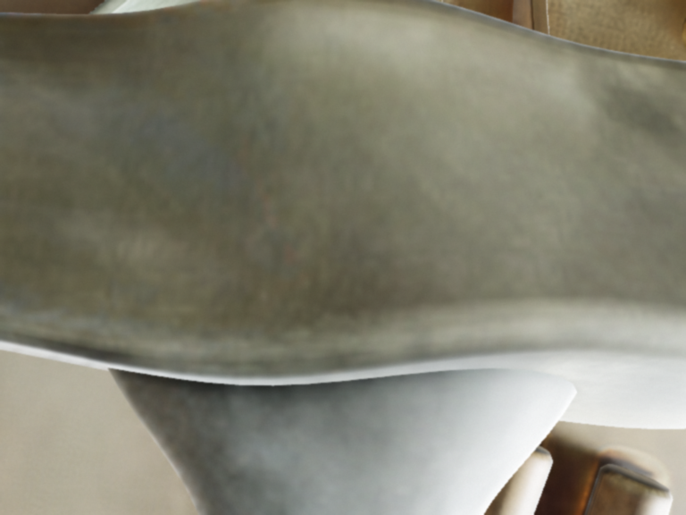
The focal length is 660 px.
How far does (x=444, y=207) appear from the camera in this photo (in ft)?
0.173

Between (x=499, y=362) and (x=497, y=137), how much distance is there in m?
0.019

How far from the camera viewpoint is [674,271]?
0.175ft

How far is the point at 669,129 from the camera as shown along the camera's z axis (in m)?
0.060

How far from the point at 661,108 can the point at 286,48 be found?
0.035 m

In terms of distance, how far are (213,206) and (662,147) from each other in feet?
0.131

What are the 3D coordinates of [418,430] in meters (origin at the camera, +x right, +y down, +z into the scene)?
(0.006, 0.014, 0.054)

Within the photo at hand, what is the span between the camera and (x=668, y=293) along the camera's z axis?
5.2 centimetres

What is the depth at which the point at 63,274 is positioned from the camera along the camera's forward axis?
0.174 ft

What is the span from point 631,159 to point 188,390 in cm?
4.3

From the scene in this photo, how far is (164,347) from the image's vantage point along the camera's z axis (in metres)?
0.051

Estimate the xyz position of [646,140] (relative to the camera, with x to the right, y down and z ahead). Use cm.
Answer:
(2.7, -1.0, 5.9)

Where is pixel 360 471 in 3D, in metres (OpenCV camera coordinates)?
(0.001, 0.018, 0.054)

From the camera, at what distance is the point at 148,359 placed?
5.2 centimetres

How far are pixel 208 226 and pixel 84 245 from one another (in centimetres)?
1.1

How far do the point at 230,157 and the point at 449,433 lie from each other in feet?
0.096

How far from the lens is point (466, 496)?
57 millimetres

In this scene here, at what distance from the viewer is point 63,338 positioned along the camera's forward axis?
0.053 metres
